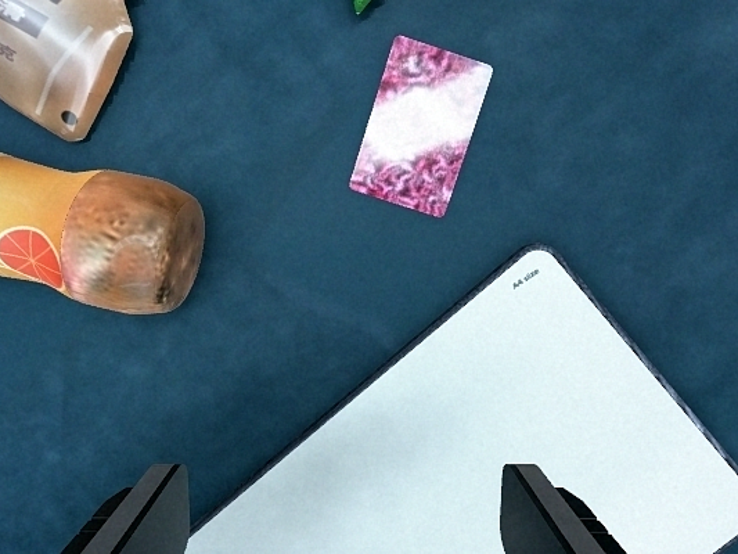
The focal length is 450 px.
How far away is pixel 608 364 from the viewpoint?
26.5 cm

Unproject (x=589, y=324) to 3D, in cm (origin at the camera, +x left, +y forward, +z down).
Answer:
(-12.4, 26.2, 2.7)

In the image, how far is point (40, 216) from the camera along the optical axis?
18.8 cm

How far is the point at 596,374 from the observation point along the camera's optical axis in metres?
0.27

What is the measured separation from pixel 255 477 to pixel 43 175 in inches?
7.67

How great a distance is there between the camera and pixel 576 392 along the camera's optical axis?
0.27m

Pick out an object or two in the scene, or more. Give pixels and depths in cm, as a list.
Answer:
- pink card (436,93): 24.6 cm
- drink bottle (11,230): 18.9 cm

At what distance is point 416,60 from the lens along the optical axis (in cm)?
24.4

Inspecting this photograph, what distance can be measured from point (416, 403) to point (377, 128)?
157mm

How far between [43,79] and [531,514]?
0.28m

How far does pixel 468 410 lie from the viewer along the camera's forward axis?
265 mm

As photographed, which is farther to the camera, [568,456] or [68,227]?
[568,456]

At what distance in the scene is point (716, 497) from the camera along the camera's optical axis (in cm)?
27.8

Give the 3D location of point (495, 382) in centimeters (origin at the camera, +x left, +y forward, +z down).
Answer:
(-7.2, 26.4, 6.1)

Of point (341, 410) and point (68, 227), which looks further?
point (341, 410)

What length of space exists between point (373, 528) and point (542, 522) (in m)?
0.21

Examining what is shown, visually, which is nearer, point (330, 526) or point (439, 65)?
point (439, 65)

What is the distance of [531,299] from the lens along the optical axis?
25.8 cm
